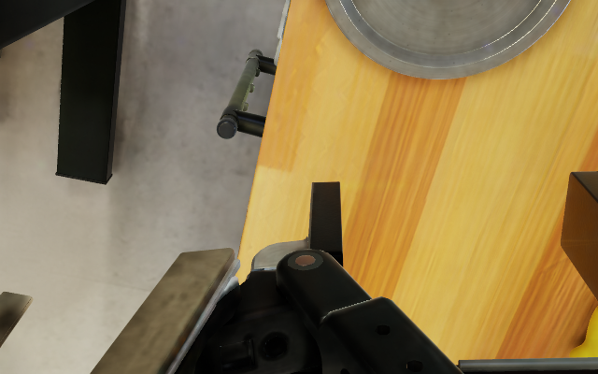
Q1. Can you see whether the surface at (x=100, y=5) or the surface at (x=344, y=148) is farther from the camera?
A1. The surface at (x=100, y=5)

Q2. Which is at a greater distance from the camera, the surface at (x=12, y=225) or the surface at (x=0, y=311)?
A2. The surface at (x=12, y=225)

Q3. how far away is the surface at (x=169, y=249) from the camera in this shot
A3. Approximately 38 inches

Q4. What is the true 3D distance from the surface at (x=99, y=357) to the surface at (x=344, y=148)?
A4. Approximately 35 inches

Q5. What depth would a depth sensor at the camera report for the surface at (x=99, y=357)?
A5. Approximately 42 inches

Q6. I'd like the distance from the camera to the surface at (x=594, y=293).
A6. Approximately 6 inches

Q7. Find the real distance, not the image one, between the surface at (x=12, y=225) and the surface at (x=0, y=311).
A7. Approximately 25 inches

